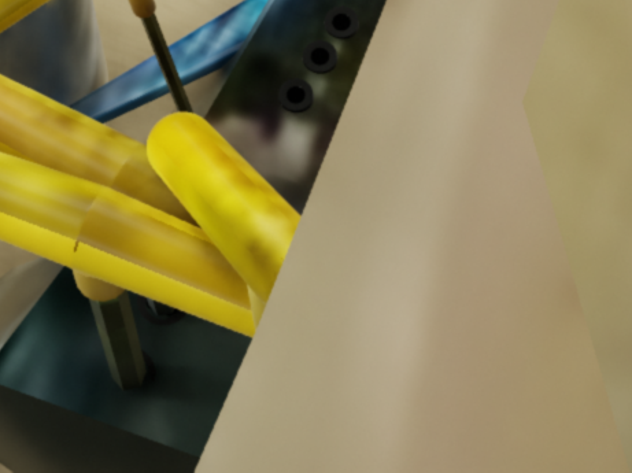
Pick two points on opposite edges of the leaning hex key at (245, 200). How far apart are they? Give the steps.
Real size ≈ 1.9 cm
Endpoints: (202, 228), (271, 185)
Size in pixels = sqrt((271 - 202)^2 + (228 - 185)^2) = 81 px
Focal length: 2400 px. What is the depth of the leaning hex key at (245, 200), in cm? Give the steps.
Depth = focal length * real size / size in pixels = 2400 * 1.9 / 81 = 56.3 cm
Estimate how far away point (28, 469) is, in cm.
74.0
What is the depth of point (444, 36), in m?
0.451
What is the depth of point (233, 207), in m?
0.553
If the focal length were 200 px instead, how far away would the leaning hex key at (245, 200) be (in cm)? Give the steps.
Depth = focal length * real size / size in pixels = 200 * 1.9 / 81 = 4.7 cm
